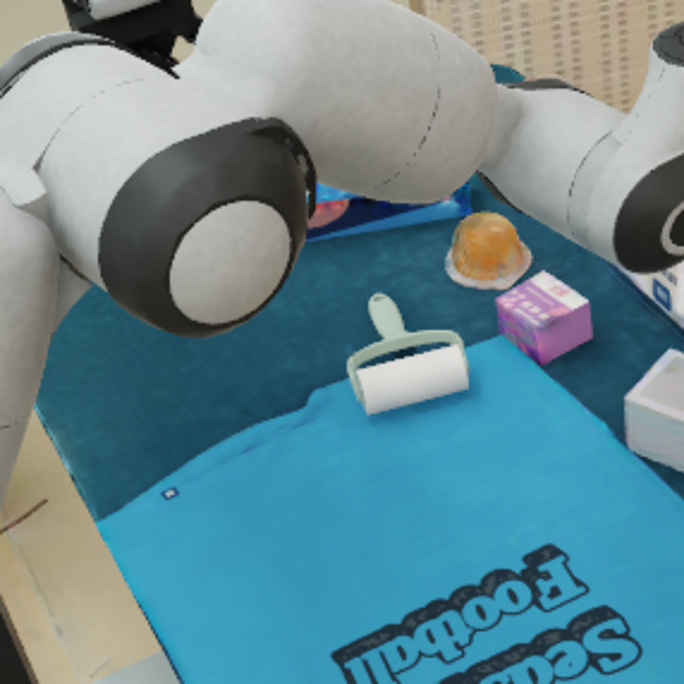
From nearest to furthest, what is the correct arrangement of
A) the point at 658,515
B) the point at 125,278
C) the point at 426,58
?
the point at 125,278 → the point at 426,58 → the point at 658,515

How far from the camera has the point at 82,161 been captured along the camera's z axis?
0.79 metres

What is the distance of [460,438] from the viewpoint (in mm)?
1466

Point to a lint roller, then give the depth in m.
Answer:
[407, 381], 1.488 m

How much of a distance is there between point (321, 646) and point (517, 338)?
0.40 metres

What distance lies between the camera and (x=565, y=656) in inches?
49.17

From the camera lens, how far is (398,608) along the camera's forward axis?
1318 millimetres

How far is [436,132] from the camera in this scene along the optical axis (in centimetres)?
87.8

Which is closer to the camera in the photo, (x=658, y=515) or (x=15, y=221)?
(x=15, y=221)

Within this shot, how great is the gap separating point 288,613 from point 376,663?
0.10m

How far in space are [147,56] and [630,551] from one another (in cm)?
57.2

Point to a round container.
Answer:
(477,235)

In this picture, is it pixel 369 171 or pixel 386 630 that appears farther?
pixel 386 630

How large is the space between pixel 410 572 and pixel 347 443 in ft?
0.59

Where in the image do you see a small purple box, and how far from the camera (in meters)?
(536, 307), 1.530 meters

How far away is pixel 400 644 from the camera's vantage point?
4.226ft

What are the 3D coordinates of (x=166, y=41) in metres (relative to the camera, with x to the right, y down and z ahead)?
(-0.144, -0.247, 1.323)

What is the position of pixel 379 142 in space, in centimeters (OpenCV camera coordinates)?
(2.0, -10.8, 86.0)

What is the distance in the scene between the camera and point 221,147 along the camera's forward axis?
0.77 m

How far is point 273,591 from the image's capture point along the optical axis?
4.449 feet
